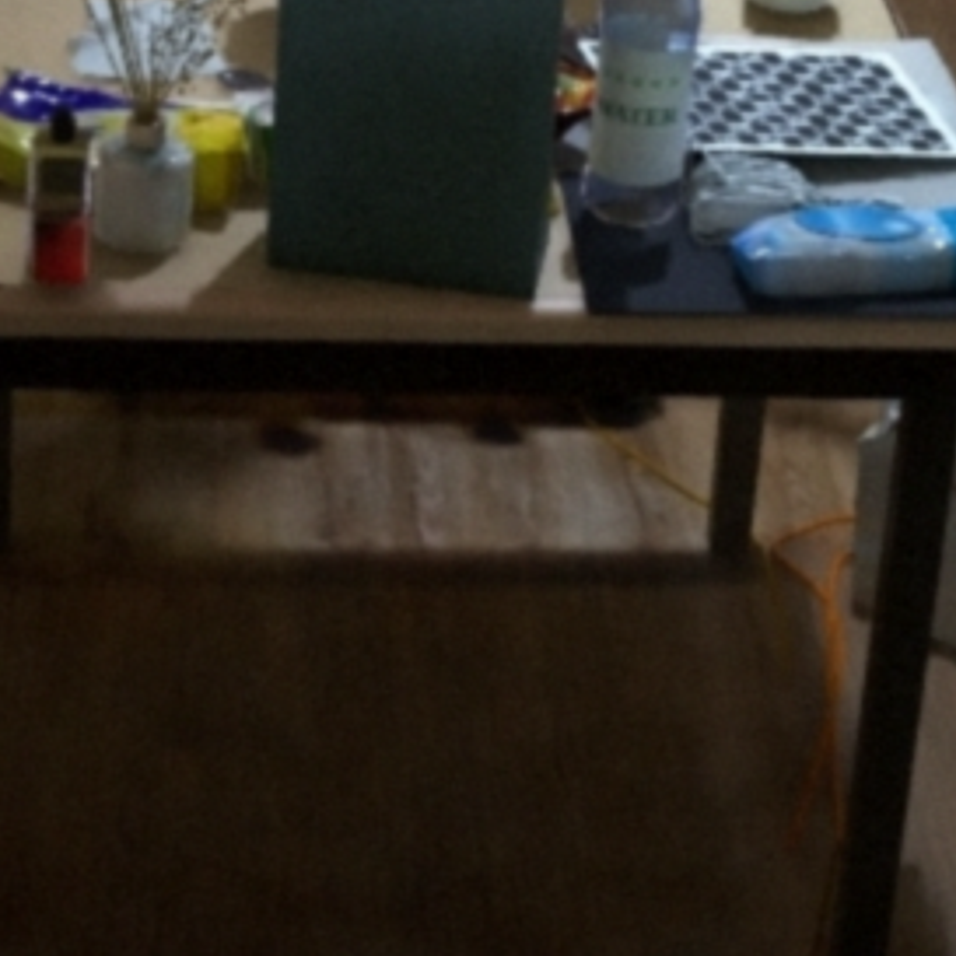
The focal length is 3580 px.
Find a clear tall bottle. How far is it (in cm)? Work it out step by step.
Pixel: (628, 194)
Opposite edges: (595, 72), (692, 83)
Span in the image = √((692 - 595)² + (83 - 72)²) = 98 px
True span ≈ 7.9 cm
Depth = focal length · true span / span in the image = 3580 · 7.9 / 98 = 288.6 cm
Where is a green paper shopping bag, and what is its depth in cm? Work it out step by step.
Pixel: (446, 166)
Opposite edges: (276, 50), (559, 69)
Span in the image = √((559 - 276)² + (69 - 50)²) = 284 px
True span ≈ 21.4 cm
Depth = focal length · true span / span in the image = 3580 · 21.4 / 284 = 269.8 cm
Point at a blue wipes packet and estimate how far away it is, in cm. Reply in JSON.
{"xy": [838, 232], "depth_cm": 287.9}
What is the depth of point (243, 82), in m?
3.099
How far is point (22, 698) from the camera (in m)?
3.540
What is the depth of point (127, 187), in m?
2.777
